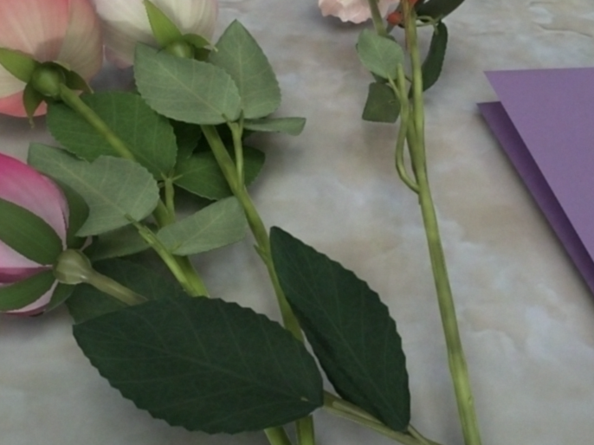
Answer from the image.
<question>Of the magenta rose located at 201,367 and the pink flower located at 46,50, is the latter farther from the camera? Yes or no?</question>
<answer>Yes</answer>
<question>Please tell me the depth of point 176,388 as seen from the camera. Answer in m.</question>
<answer>~0.158 metres</answer>
<question>depth of the pale pink rose located at 151,30
Answer in m.</question>
<answer>~0.291 metres</answer>
<question>For this image, is point 66,253 less than 0.14 metres away from the camera? Yes or no?</question>
<answer>No</answer>
<question>I want to know how far the magenta rose located at 201,367 is from the pale pink rose located at 151,30. Answer in m.</question>
<answer>~0.182 metres</answer>
<question>Point 591,10 vs point 114,386: how much deeper into the scene is the first? Answer in m.</question>
<answer>~0.242 metres</answer>
<question>For point 480,254 and point 0,105, whose distance to the camera is larger?</question>
<answer>Point 0,105</answer>
<question>So how far is point 480,254 from the pink flower located at 46,50? Answer in m.</question>
<answer>~0.200 metres</answer>
